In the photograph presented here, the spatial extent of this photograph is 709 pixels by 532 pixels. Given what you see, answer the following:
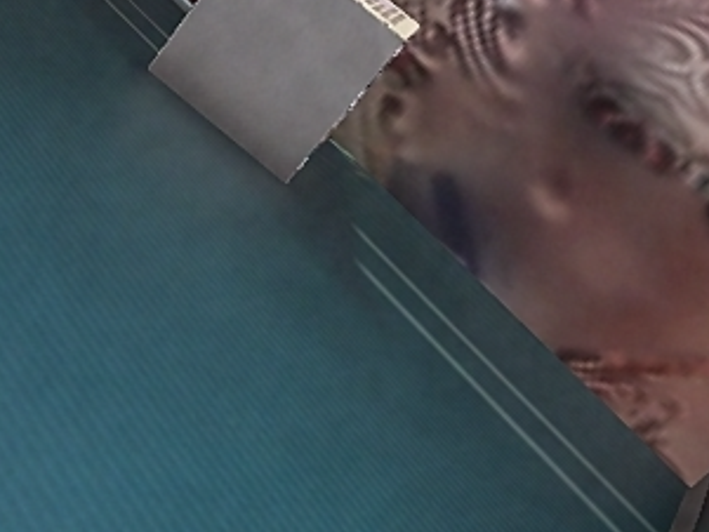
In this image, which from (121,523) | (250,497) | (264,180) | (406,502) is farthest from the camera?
(264,180)

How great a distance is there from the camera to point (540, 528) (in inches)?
7.06

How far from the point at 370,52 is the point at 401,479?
0.101m

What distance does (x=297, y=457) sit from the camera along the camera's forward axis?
0.464 feet

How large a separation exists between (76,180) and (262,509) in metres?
0.065

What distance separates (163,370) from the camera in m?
0.134

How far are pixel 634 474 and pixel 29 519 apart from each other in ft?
0.559

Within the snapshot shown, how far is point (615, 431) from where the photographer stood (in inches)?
9.94

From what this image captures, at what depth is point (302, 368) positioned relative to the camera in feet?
0.536

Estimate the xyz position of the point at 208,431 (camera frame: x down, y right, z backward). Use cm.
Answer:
(2.2, -2.0, -13.1)

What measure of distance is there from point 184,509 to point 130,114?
0.104 metres

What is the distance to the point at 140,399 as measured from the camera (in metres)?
0.125

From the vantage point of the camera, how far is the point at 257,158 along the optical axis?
9.00 inches

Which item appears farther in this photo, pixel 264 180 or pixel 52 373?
pixel 264 180

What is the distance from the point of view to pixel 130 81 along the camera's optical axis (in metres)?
0.211

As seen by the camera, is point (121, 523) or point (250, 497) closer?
point (121, 523)

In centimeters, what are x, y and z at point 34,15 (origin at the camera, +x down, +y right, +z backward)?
(-5.5, -7.0, -20.1)
